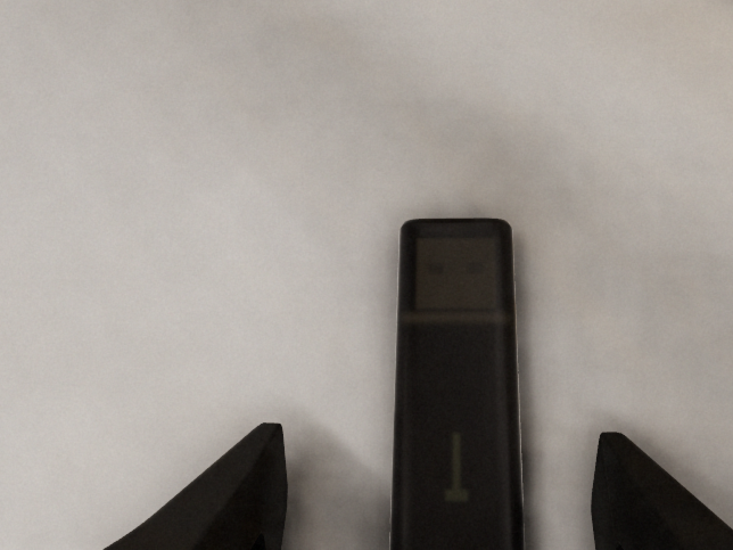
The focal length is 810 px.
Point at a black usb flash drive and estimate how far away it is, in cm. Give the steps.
Pixel: (451, 494)
Edge pixels: (393, 383), (518, 383)
Apparent size = 518 - 393 = 125 px
Actual size ≈ 1.8 cm
Depth = focal length × actual size / apparent size = 810 × 1.8 / 125 = 11.7 cm
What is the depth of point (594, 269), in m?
0.132
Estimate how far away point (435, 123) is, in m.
0.146
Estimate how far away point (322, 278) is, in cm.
13.3
